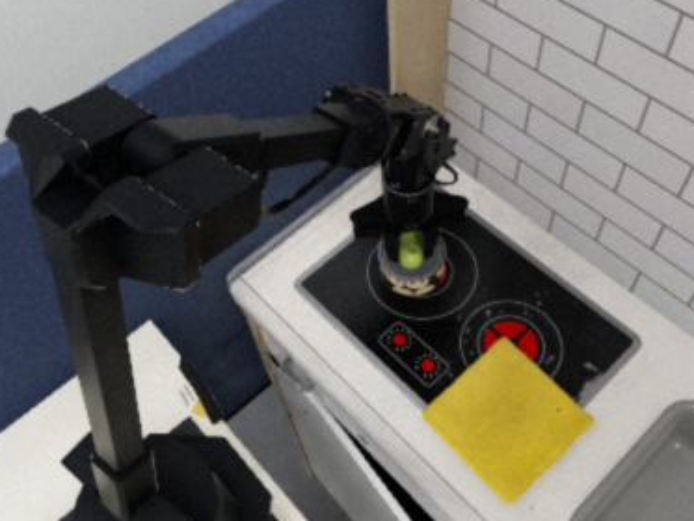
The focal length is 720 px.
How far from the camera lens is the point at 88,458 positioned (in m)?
0.48

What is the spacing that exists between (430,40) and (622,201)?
8.82 inches

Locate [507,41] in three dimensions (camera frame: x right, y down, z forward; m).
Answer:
(0.137, -0.187, 0.619)

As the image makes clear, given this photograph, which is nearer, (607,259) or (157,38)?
(607,259)

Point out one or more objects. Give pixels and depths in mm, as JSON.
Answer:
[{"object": "oven door", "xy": [317, 434], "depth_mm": 893}, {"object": "yellow cloth", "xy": [482, 419], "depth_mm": 641}]

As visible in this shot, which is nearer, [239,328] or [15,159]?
[15,159]

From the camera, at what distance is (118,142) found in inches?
12.82

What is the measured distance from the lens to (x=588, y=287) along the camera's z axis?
0.71 meters

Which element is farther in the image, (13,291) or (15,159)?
(13,291)

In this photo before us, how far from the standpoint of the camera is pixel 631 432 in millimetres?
633

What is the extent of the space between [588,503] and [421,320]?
0.22 meters

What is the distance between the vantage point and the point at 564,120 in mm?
625

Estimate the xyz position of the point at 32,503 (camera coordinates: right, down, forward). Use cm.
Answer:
(-27.7, 21.4, 63.9)

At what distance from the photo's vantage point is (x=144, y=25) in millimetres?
1601

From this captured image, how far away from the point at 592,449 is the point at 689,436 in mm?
112

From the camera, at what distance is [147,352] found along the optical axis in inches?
27.98

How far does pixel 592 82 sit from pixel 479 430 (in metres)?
0.31

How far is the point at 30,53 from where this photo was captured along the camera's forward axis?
4.774 ft
